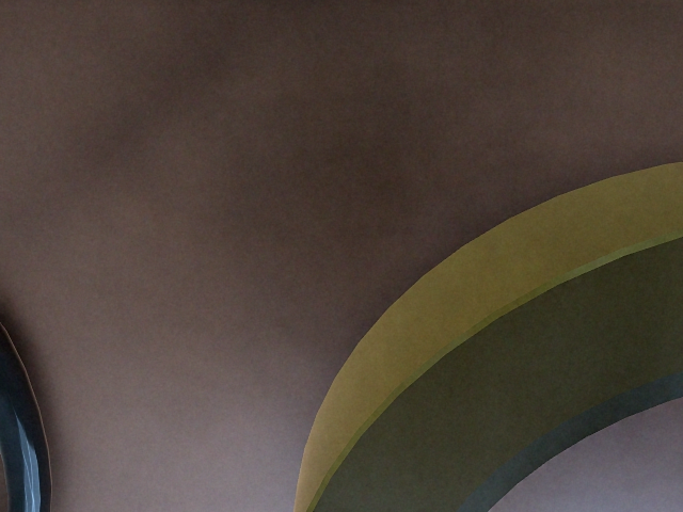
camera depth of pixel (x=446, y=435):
0.060 m
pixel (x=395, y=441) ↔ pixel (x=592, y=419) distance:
0.019 m
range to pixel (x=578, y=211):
0.064 m
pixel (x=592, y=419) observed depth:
0.059 m
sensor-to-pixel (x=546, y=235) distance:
0.063 m
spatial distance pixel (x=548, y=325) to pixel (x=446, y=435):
0.015 m
